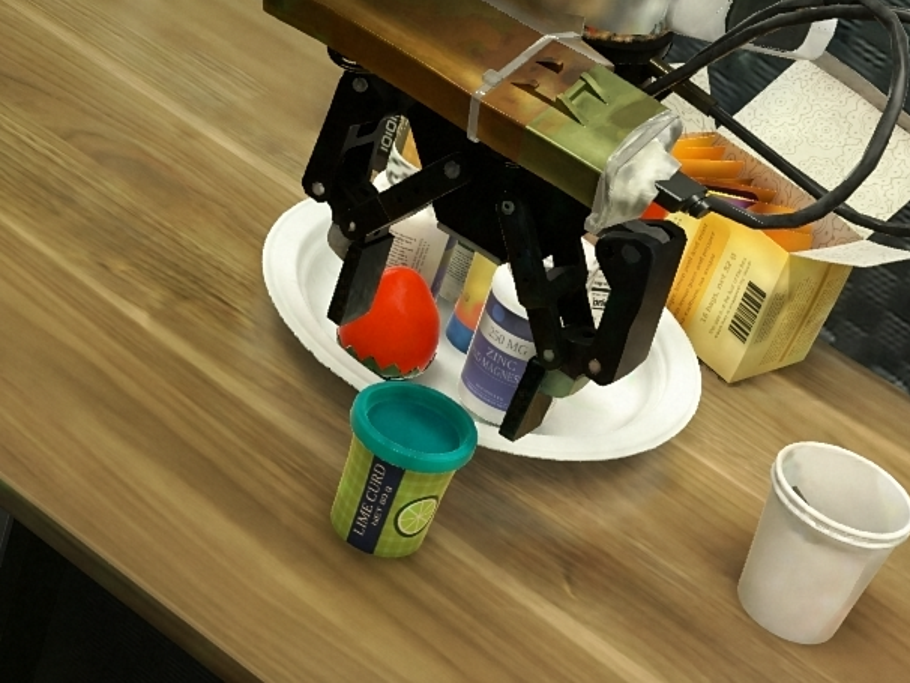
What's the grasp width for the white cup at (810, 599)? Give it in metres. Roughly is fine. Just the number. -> 0.05
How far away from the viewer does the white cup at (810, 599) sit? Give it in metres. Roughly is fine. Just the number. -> 0.80
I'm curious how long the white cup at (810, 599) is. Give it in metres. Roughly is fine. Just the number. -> 0.08
